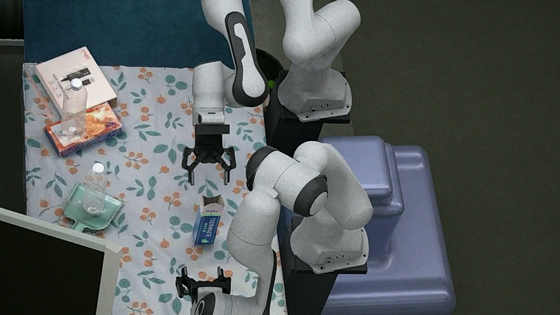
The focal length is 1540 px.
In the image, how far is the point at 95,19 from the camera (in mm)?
4650

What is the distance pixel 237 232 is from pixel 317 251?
1.855 feet

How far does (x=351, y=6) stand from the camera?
14.202ft

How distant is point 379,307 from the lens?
4.710 m

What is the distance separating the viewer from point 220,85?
164.69 inches

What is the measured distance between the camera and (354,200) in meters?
3.986

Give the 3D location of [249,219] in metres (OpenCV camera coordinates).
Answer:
(-0.074, 0.149, 3.706)

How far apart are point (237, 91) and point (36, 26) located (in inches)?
31.70

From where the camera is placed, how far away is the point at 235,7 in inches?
164.69

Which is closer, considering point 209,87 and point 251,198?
point 251,198

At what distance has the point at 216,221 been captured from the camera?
165.46 inches

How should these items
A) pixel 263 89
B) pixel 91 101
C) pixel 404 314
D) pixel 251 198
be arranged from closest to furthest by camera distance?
pixel 251 198 < pixel 263 89 < pixel 91 101 < pixel 404 314

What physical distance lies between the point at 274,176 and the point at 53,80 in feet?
3.335

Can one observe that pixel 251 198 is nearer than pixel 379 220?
Yes

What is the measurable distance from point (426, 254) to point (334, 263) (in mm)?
590

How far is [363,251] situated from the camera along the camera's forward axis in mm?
4361

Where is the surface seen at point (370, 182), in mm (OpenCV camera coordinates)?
(263, 72, 4477)

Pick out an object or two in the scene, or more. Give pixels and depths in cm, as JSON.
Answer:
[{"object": "clear bottle", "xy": [92, 202], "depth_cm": 424.2}, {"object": "blue toothpaste box", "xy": [210, 221], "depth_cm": 420.2}]
